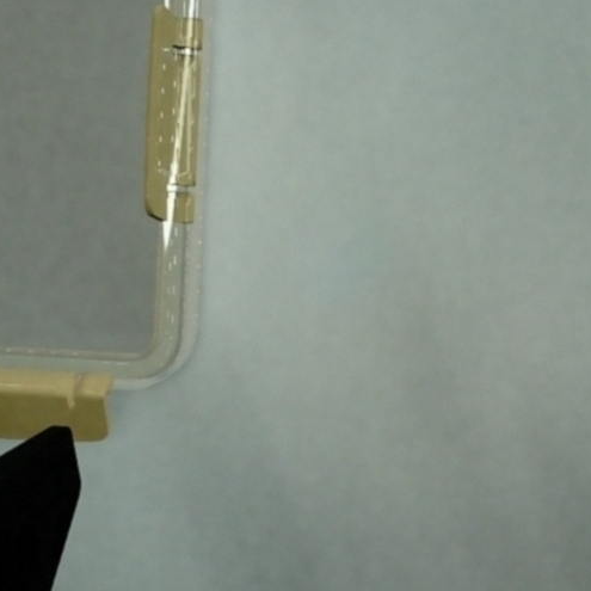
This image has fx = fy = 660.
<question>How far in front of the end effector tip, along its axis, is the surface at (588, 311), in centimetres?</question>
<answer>11.1 centimetres</answer>
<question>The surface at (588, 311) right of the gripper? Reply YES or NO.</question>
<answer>YES</answer>
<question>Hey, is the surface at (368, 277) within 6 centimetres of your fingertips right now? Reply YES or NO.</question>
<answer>NO</answer>
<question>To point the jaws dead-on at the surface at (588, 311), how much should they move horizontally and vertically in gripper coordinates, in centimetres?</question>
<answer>8.0 centimetres to the right; 3.8 centimetres down</answer>
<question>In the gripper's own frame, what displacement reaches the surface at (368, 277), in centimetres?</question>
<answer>0.6 centimetres to the right; 2.8 centimetres down; 11.5 centimetres forward</answer>
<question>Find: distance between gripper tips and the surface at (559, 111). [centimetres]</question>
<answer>15.7 centimetres</answer>
